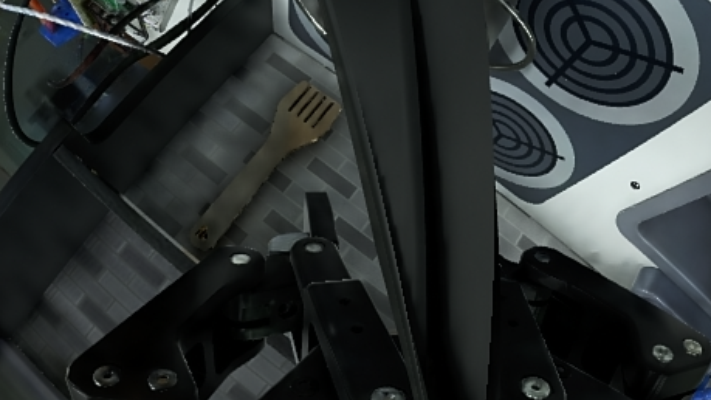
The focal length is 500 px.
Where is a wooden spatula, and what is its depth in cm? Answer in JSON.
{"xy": [285, 120], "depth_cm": 40.7}
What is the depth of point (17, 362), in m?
0.334
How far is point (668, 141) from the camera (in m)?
0.224
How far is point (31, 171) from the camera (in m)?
0.275
